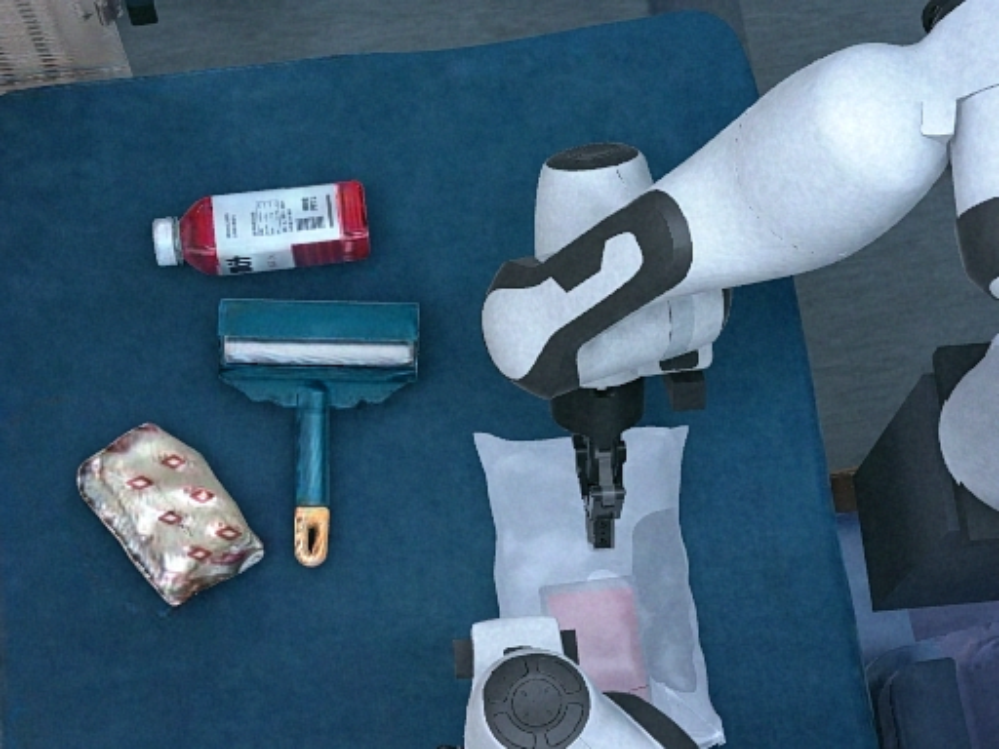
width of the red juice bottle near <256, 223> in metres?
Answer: 0.07m
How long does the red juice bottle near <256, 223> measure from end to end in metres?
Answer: 0.17m
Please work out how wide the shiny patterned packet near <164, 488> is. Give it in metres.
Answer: 0.09m
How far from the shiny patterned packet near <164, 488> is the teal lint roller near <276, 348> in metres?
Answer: 0.15m
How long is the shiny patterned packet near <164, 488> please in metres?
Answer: 0.14m
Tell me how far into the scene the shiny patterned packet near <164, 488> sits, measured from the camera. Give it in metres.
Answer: 1.75m
